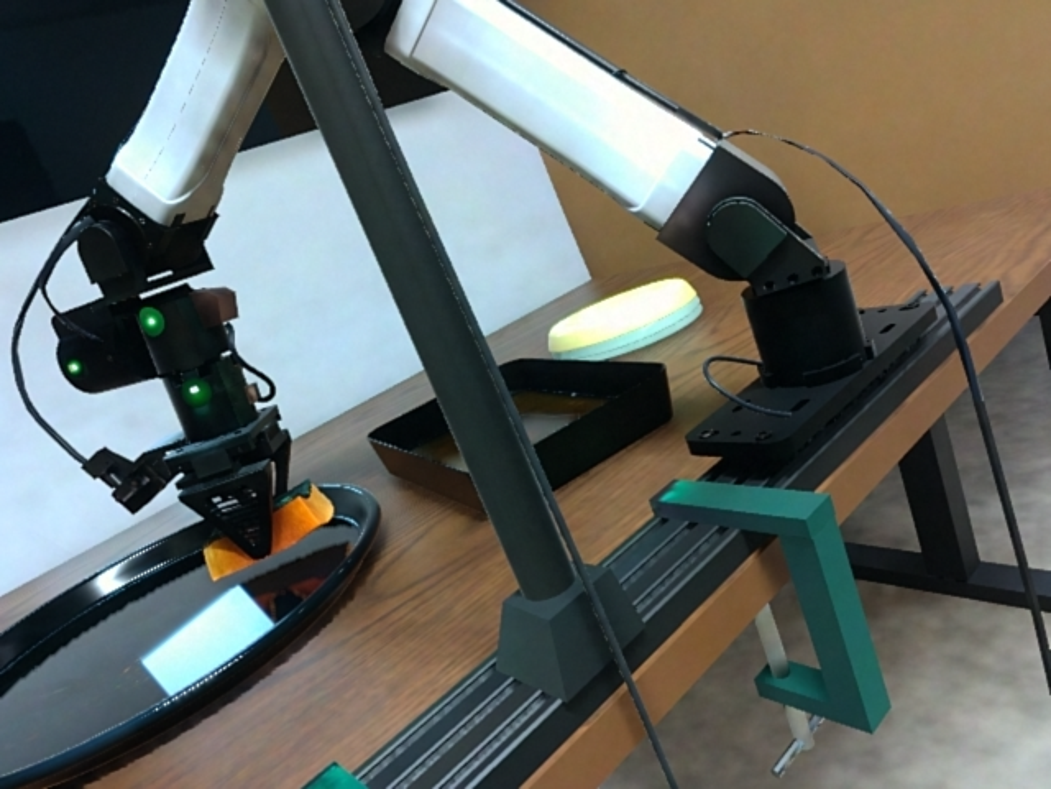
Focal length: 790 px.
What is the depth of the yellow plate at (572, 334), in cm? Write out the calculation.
Actual size ≈ 17.5 cm
Edges: (548, 343), (691, 286)
Apparent size = √((691 − 548)² + (343 − 286)²) = 154 px
Depth = focal length × actual size / apparent size = 790 × 17.5 / 154 = 89.8 cm
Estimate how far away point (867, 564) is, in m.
1.535
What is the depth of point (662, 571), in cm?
38.6
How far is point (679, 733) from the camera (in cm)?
135.0
